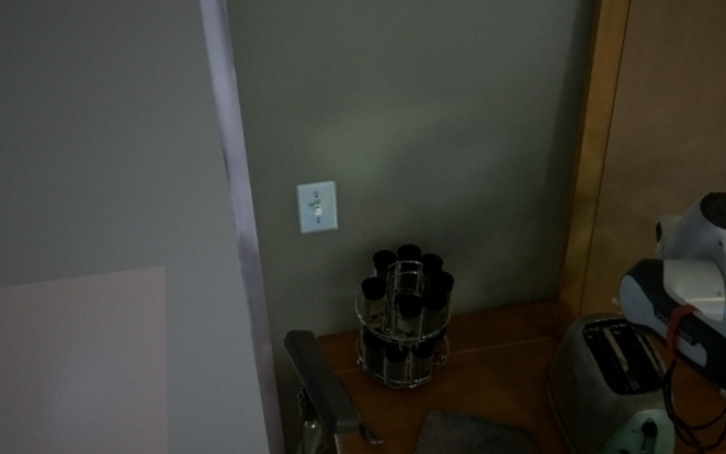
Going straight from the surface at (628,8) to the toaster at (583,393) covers 0.62 metres.
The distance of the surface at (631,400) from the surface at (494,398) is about 0.30 metres.
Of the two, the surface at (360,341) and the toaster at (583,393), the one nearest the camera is the toaster at (583,393).
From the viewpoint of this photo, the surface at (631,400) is 1.35 metres away.
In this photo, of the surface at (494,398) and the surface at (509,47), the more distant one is the surface at (494,398).
